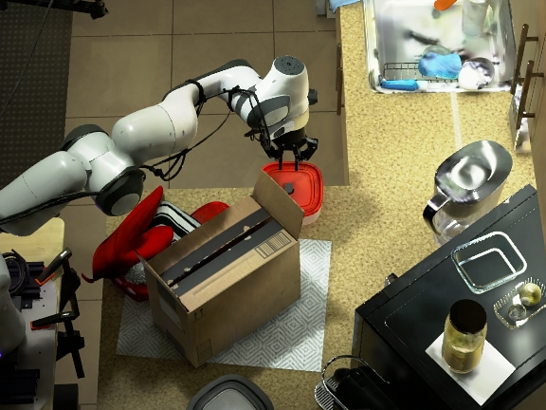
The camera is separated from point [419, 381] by 3.04 m.
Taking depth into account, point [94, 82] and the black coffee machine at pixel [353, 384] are 2.15 m apart.
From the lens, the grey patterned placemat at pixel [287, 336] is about 3.42 m away.
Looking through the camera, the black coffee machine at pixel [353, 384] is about 3.10 m away.
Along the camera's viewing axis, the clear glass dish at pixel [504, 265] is 3.17 m out.
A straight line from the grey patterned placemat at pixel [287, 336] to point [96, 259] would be 0.49 m long.
